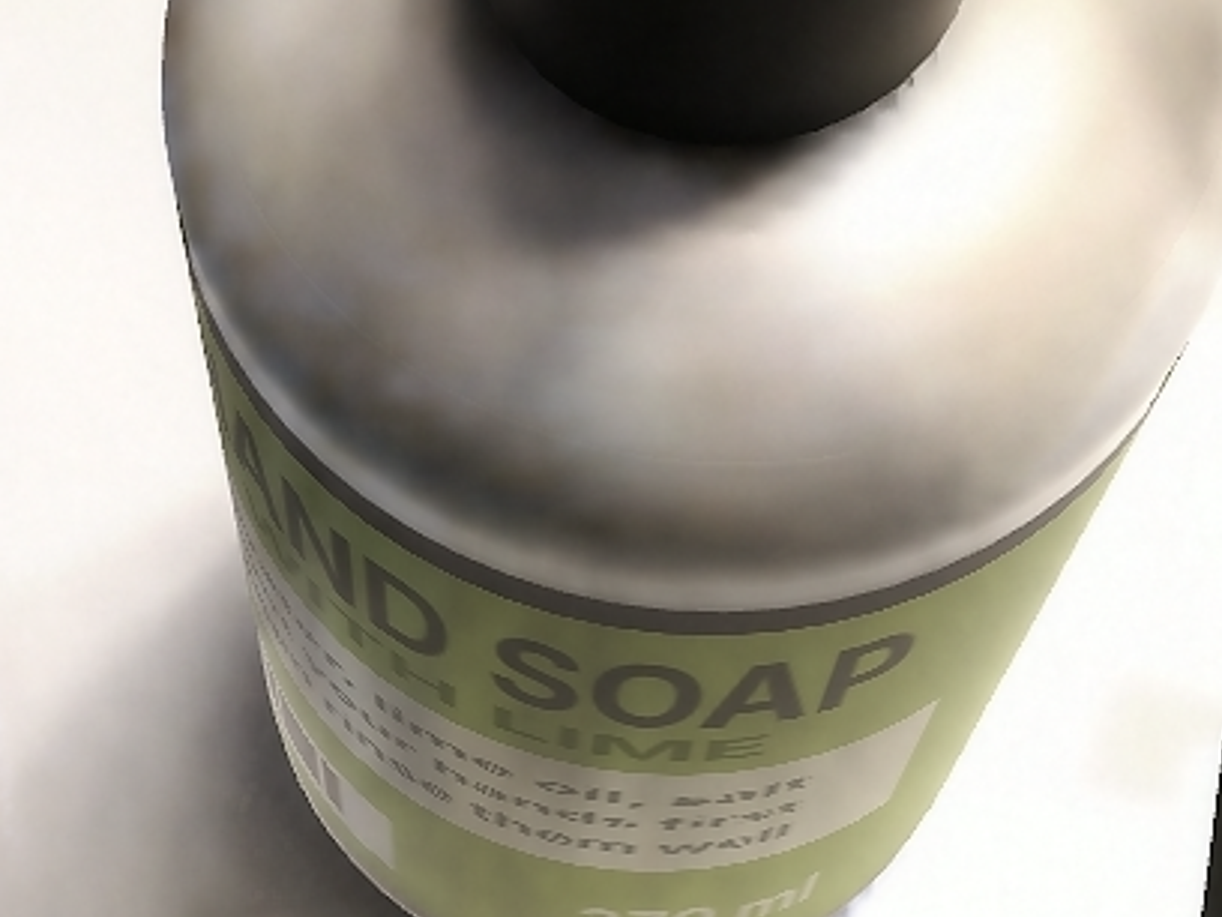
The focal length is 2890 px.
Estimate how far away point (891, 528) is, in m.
0.163
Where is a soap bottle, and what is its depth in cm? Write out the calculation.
Location: (540, 382)
Edges: (183, 245), (1167, 383)
Size in the image = sqrt((1167 - 183)**2 + (383 - 245)**2) = 994 px
Real size ~ 5.8 cm
Distance from the camera = focal length * real size / size in the image = 2890 * 5.8 / 994 = 16.9 cm
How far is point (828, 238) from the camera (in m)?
0.158
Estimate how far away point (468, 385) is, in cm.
15.9
